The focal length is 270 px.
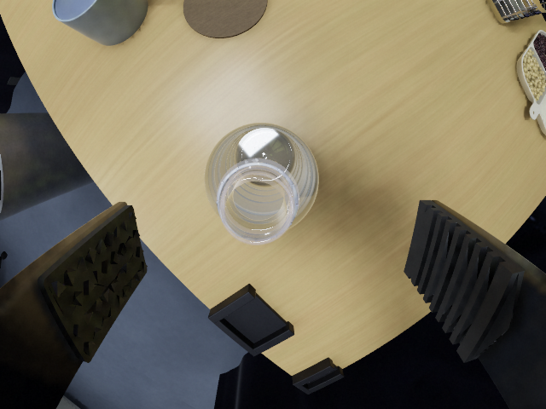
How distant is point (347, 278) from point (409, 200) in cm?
13.4

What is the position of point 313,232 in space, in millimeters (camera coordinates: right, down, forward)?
(50, 34, 327)

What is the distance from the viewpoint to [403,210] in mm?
321

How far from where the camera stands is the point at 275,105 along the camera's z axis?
286 mm

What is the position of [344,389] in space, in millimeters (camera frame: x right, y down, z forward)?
(263, 685, 795)

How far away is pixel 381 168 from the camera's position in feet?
1.004

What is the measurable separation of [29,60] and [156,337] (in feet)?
4.856

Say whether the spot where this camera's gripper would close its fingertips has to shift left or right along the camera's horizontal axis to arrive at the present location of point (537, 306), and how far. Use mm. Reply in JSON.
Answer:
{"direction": "right", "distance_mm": 43}

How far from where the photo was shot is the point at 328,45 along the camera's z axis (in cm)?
26.7

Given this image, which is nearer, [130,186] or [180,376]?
[130,186]

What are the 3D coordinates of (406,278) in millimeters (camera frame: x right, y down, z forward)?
(197, 109, 349)

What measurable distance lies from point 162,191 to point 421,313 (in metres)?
0.437

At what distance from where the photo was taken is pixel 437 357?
0.677m

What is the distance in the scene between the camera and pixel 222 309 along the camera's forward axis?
13.07 inches

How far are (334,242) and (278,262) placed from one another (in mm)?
77

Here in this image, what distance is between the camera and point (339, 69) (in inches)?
10.81

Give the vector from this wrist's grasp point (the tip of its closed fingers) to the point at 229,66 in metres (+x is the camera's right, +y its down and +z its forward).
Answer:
(-0.051, -0.167, 0.201)

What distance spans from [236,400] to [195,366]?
41.0 centimetres

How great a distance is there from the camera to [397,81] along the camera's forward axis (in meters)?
0.277

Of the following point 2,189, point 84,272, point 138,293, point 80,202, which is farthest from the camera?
point 138,293

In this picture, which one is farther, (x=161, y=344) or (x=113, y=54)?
(x=161, y=344)

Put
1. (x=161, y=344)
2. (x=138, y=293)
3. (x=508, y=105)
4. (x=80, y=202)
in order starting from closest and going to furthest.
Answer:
(x=508, y=105) → (x=80, y=202) → (x=138, y=293) → (x=161, y=344)

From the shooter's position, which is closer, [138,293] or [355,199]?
[355,199]

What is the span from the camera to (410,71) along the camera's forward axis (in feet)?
0.895

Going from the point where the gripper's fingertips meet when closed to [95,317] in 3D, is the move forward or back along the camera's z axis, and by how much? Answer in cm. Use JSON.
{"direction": "back", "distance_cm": 2.5}

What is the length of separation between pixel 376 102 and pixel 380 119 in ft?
0.070

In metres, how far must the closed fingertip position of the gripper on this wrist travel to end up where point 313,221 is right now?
0.256
